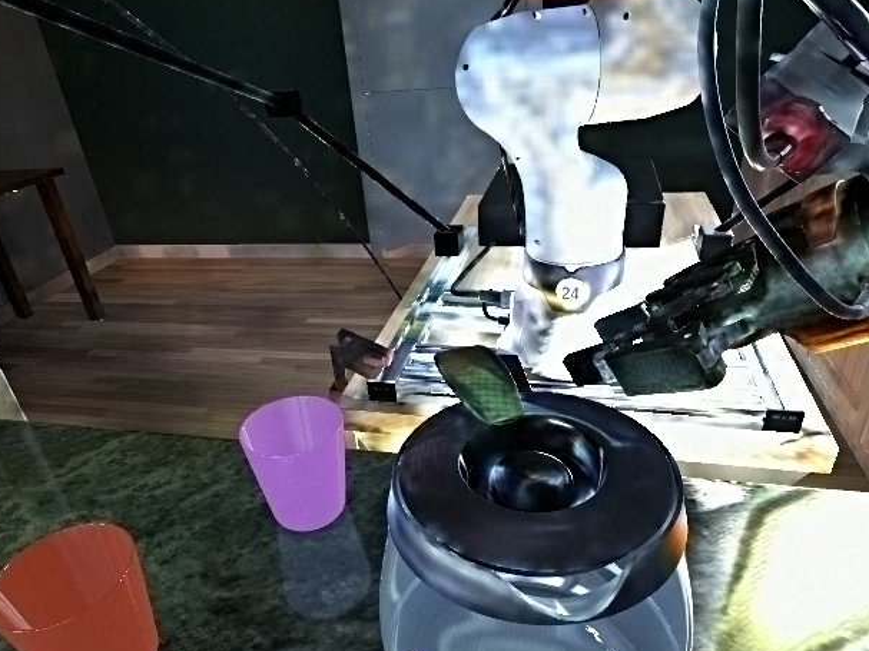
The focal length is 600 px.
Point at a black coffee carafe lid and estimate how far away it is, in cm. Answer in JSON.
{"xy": [551, 475], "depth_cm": 25.9}
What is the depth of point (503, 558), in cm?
21.9
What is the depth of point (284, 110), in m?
0.936
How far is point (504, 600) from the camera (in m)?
0.217
